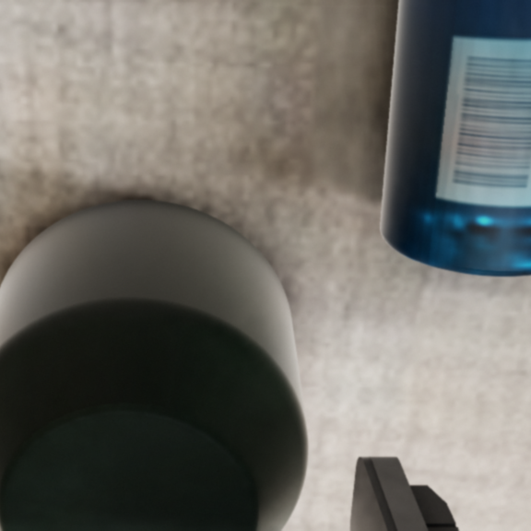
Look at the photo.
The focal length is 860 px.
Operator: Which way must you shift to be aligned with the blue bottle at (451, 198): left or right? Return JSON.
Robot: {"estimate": "right"}
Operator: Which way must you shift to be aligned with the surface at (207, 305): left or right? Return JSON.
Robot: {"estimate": "right"}
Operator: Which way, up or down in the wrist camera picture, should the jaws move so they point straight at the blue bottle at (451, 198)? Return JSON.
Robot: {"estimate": "up"}
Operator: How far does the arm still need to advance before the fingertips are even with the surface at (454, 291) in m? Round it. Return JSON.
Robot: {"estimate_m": 0.05}
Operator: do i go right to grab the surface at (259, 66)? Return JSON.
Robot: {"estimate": true}
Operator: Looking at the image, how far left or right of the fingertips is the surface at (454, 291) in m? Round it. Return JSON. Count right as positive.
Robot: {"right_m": 0.08}
